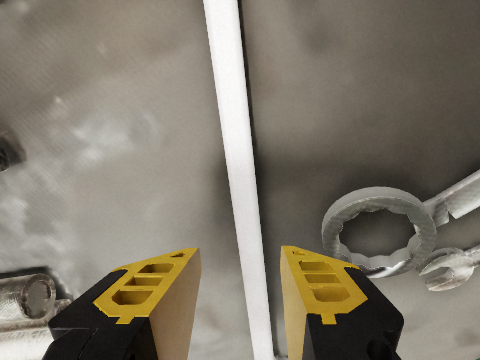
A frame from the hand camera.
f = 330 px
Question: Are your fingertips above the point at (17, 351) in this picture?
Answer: Yes

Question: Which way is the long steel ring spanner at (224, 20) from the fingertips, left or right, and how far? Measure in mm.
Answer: 8 mm to the left

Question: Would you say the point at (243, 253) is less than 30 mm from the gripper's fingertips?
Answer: No

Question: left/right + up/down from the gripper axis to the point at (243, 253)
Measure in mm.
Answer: 2 mm to the left, 35 mm down

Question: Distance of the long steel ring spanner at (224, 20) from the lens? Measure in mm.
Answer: Approximately 150 mm

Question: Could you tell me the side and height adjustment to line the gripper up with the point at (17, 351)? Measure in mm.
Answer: 162 mm to the left, 112 mm down

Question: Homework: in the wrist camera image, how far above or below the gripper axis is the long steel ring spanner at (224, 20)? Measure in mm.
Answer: 97 mm up

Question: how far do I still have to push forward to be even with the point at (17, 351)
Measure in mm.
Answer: Approximately 33 mm

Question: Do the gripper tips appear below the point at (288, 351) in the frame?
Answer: No

